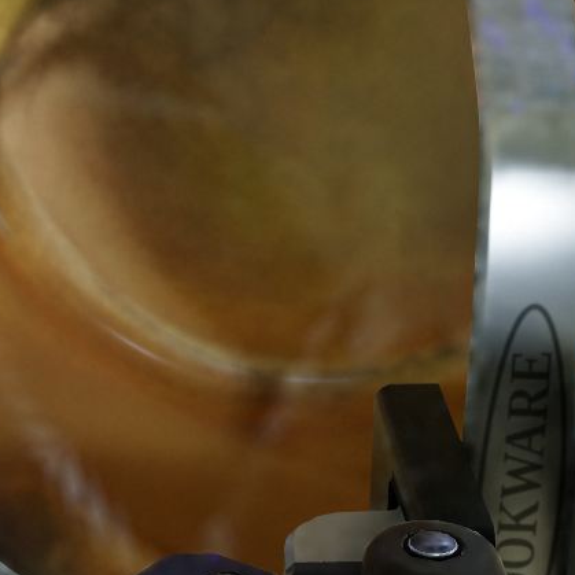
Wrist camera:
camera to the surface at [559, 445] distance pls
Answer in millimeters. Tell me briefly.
Maybe 147 mm.

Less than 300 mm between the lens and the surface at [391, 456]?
yes

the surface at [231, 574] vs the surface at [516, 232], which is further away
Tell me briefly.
Looks like the surface at [516, 232].

